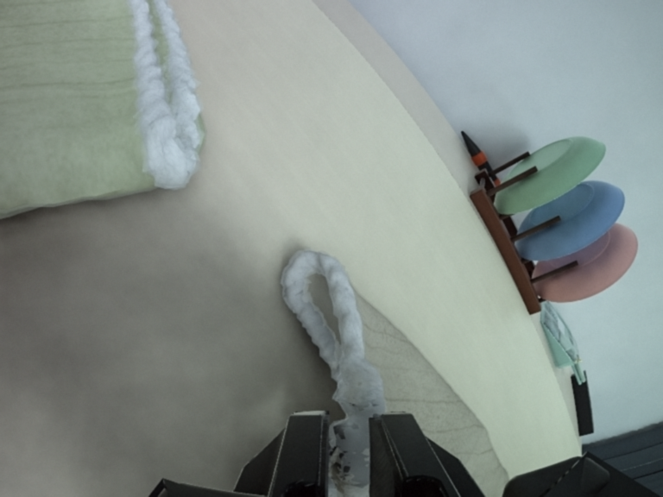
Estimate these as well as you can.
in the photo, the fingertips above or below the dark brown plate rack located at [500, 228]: Below.
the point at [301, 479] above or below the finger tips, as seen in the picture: Below.
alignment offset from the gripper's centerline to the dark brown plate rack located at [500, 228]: Right by 22 cm, up by 10 cm.
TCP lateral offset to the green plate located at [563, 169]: Right by 27 cm.
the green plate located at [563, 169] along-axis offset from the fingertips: 21 cm.
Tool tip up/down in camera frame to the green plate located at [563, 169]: Up.
